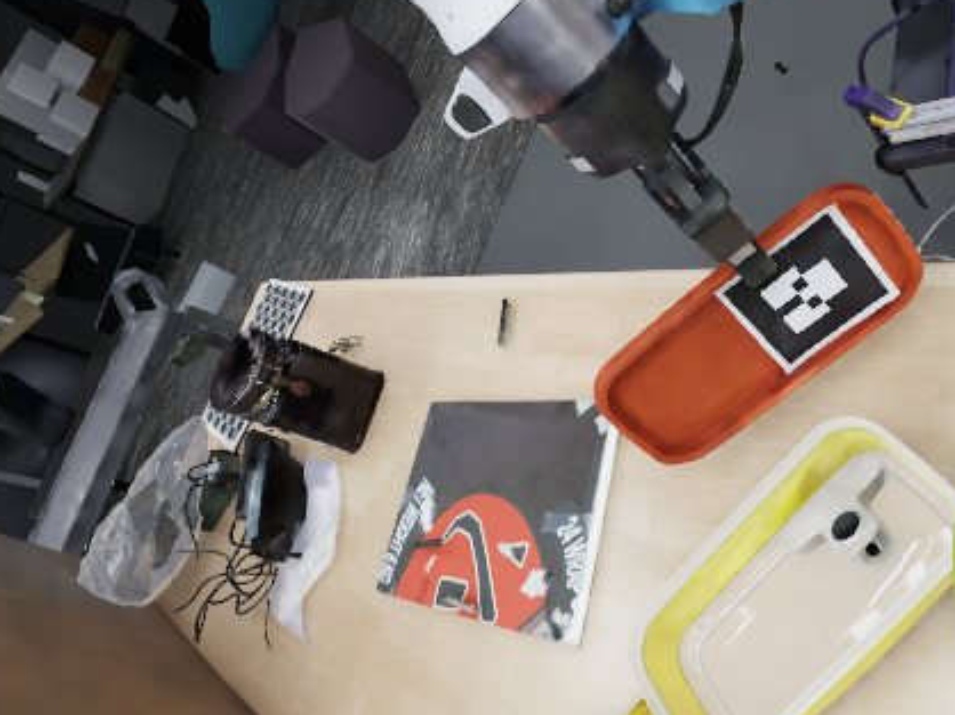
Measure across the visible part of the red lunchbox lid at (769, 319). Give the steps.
Actual span ≈ 23.6 cm
Edge pixels: (621, 433), (897, 221)
Apparent span = sqrt((897 - 621)^2 + (433 - 221)^2) = 348 px
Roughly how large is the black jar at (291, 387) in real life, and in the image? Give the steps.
Actual span ≈ 19.7 cm
Edge pixels: (219, 363), (372, 415)
Apparent span = sqrt((372 - 219)^2 + (415 - 363)^2) = 162 px
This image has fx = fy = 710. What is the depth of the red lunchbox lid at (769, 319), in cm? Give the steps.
Depth = focal length * actual span / apparent span = 710 * 23.6 / 348 = 48.1 cm
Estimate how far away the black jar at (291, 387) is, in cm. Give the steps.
Depth = focal length * actual span / apparent span = 710 * 19.7 / 162 = 86.3 cm
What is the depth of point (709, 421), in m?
0.538
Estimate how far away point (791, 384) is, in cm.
51.6
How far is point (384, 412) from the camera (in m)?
0.939
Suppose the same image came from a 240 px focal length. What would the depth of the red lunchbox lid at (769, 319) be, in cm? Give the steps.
Depth = focal length * actual span / apparent span = 240 * 23.6 / 348 = 16.3 cm
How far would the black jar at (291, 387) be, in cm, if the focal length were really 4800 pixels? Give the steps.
Depth = focal length * actual span / apparent span = 4800 * 19.7 / 162 = 583.7 cm
